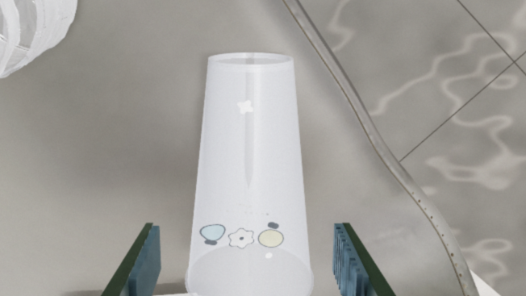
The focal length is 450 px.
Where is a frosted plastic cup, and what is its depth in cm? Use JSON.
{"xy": [234, 256], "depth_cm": 25.5}
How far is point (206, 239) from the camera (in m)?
0.263
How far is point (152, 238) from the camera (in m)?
0.198
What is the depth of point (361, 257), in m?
0.180
